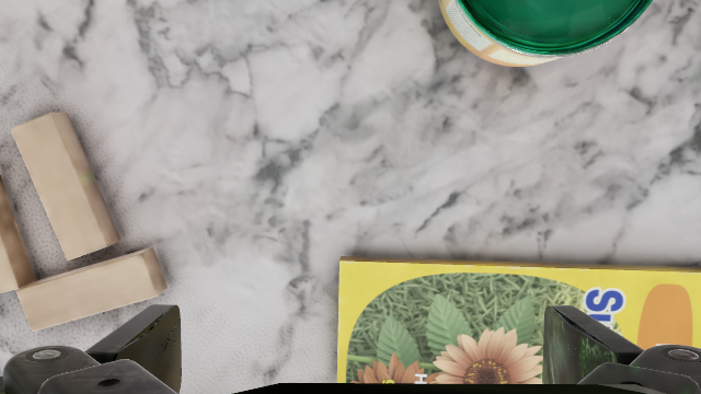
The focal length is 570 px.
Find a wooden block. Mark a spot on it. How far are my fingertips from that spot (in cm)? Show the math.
Where the fingertips would meet: at (358, 329), depth ≈ 14.8 cm
Wooden block: at (127, 271), depth ≈ 30.4 cm
Ahead = object depth - fingertip depth = 30.4 - 14.8 = 15.6 cm
Right of the fingertips ≈ -12.0 cm
Down from the fingertips ≈ 0.6 cm
Straight-line distance = sqrt(ahead^2 + right^2 + down^2) = sqrt(15.6^2 + (-12.0)^2 + 0.6^2) = 19.7 cm
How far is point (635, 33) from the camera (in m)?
0.286
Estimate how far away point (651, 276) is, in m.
0.293
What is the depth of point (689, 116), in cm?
29.0
